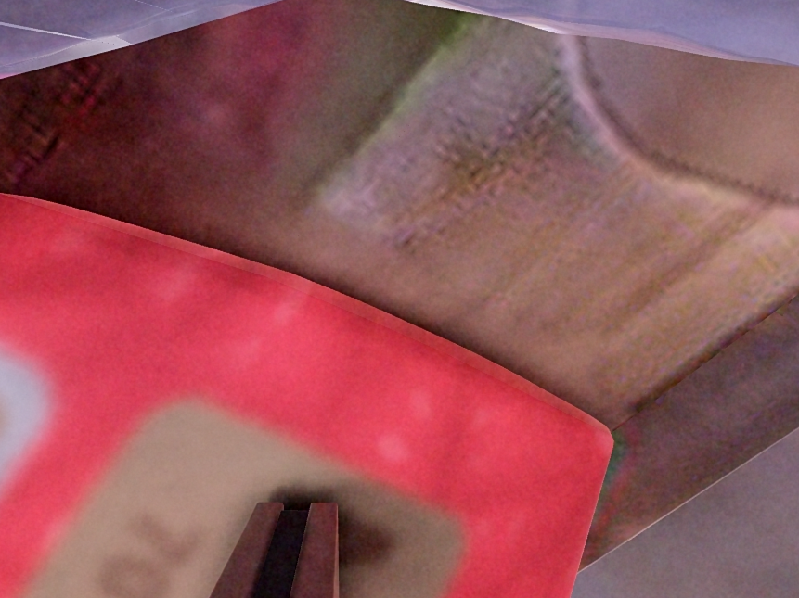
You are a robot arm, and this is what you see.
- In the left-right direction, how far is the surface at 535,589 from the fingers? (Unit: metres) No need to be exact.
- Right by 0.05 metres.
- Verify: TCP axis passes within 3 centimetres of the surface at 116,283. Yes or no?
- No.
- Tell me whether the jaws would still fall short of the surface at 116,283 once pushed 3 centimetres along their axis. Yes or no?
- No.
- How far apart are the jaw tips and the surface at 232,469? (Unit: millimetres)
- 19 millimetres.
